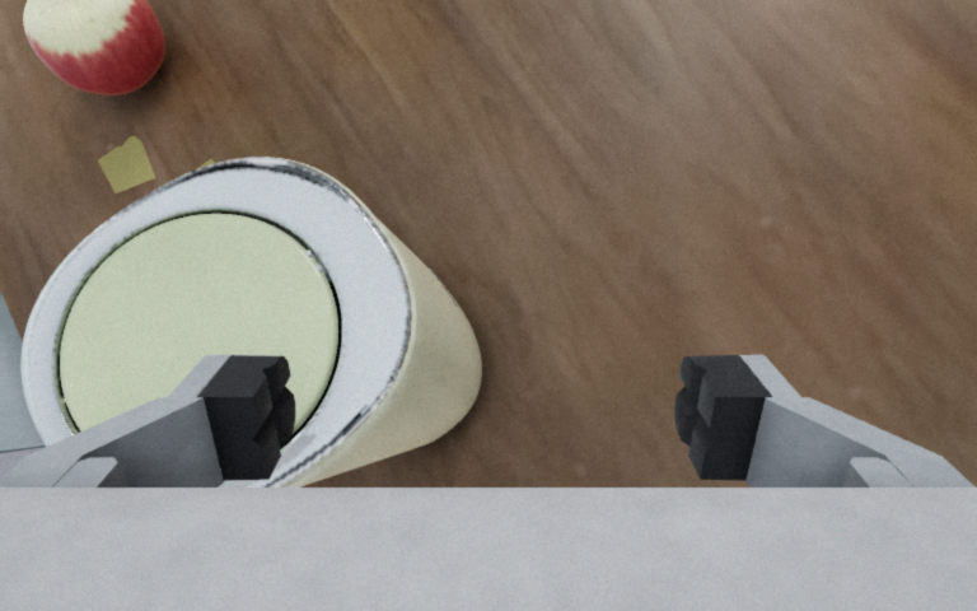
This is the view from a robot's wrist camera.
how far to pixel (150, 1) from gripper tips in each direction
Answer: 0.238 meters to the left; 0.087 meters up; 0.364 meters forward.
How far would the fingers have to move in a straight line to touch pixel (749, 295)?
Answer: Approximately 0.238 meters.
how much further forward from the gripper tips to pixel (897, 24)
Answer: Approximately 0.243 meters.
How far should the hand move laterally to line up with pixel (897, 24)?
Answer: 0.218 meters to the right.
